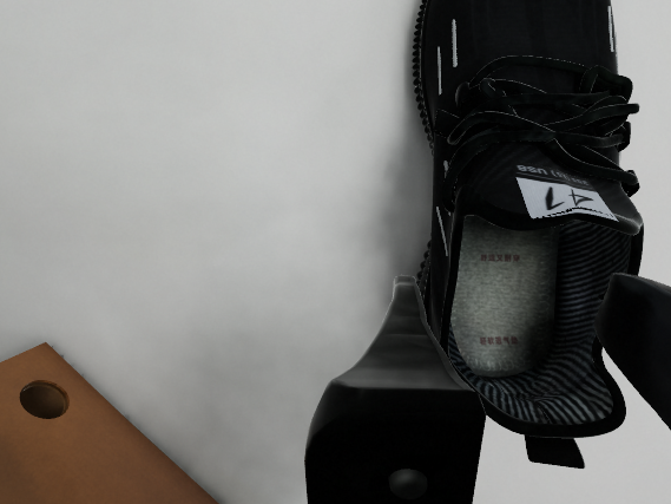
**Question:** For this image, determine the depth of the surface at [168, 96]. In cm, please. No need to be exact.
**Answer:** 24

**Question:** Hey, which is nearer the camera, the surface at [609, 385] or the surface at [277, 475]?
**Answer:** surface at [609, 385]

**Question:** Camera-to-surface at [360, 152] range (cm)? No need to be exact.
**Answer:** 23

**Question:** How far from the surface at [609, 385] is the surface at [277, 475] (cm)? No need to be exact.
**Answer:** 21

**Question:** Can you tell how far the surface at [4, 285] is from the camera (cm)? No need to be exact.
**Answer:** 26

